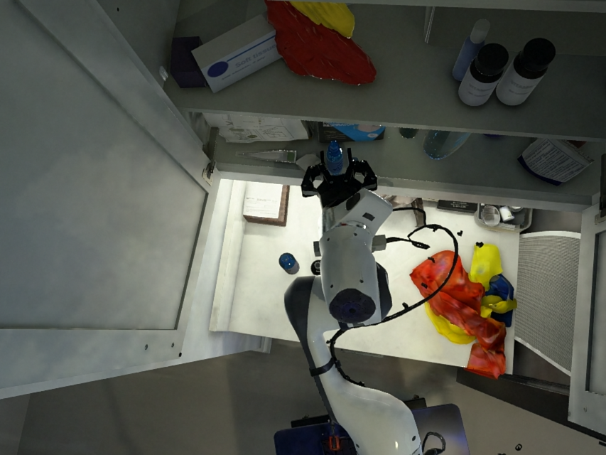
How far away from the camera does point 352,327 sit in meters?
0.863

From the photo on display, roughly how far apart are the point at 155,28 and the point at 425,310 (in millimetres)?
1072

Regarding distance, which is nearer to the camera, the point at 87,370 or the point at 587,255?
the point at 87,370

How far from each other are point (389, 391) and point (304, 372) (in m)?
0.404

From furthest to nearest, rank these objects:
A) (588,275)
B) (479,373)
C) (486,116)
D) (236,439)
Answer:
(236,439), (479,373), (588,275), (486,116)

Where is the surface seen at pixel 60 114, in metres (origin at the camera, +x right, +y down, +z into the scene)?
(-0.247, -0.114, 0.488)

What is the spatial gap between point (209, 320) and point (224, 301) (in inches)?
3.08

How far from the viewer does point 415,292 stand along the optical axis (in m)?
1.474

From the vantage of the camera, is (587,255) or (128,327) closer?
(128,327)

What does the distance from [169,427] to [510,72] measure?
223.8cm

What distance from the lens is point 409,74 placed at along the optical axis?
77.2 centimetres

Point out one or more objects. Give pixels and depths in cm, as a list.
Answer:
- yellow plastic bag (488,257): 145.1 cm
- red plastic bag (491,333): 139.1 cm

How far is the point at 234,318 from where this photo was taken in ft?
4.924

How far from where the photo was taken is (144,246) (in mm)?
739

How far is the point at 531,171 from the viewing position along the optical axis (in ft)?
3.183

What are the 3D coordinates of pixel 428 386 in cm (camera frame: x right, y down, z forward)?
(57.5, 73.3, 229.3)

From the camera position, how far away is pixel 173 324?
92.5 cm

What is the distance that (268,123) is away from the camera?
938 mm
